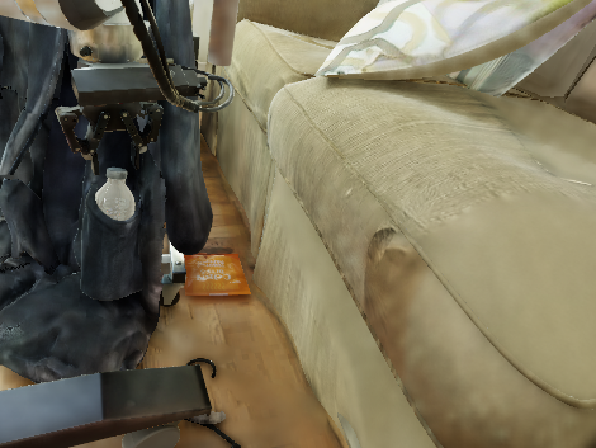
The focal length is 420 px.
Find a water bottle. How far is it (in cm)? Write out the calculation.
Position in the image: (112, 203)
Edges: (106, 182), (124, 220)
Size in pixels = √((124 − 106)² + (220 − 182)²) = 42 px
Real size ≈ 6.5 cm
Depth = focal length × real size ÷ size in pixels = 420 × 6.5 ÷ 42 = 65.0 cm
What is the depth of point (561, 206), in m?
0.404
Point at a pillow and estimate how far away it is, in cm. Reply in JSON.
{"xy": [458, 32], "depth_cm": 60.4}
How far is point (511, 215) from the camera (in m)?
0.390
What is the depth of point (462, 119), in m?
0.594
